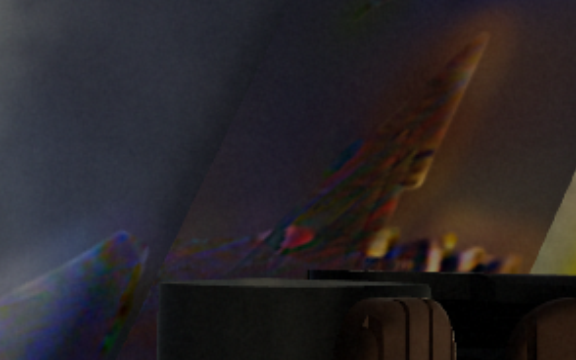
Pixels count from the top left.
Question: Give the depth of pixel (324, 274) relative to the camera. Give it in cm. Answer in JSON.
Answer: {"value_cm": 7.3}

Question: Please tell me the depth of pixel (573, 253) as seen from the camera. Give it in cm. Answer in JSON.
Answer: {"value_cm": 14.0}

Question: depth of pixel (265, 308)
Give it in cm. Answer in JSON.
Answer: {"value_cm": 4.7}

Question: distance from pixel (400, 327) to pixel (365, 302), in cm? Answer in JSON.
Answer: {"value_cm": 0.3}

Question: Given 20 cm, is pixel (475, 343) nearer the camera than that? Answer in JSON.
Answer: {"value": true}

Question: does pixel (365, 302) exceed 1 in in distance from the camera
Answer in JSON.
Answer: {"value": true}

